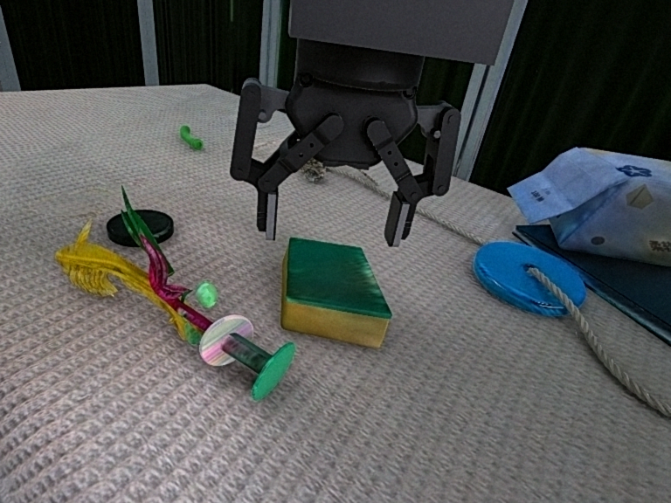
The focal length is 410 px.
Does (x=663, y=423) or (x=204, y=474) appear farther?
(x=663, y=423)

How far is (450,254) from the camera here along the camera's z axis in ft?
1.44

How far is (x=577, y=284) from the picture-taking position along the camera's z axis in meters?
0.39

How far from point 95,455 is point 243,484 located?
0.253 ft

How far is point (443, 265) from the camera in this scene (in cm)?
41.9

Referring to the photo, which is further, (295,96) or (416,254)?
(416,254)

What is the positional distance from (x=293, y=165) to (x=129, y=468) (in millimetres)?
187

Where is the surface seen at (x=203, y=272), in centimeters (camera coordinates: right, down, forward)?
(-11.4, 1.8, 35.4)

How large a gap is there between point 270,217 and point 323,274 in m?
0.07

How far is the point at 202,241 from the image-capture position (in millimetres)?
396

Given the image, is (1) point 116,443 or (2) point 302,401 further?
(2) point 302,401

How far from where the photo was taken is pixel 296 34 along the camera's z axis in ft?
0.54

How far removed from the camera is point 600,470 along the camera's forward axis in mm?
242

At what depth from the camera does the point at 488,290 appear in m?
0.39

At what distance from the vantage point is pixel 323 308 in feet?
0.97

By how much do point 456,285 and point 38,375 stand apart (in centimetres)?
32.7

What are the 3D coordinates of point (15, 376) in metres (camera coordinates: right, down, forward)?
(-0.189, 0.074, 0.243)

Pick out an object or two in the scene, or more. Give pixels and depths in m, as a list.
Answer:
- colorful toy (80, 271): 0.303 m
- knotted rope (563, 296): 0.364 m
- blue disc (495, 266): 0.397 m
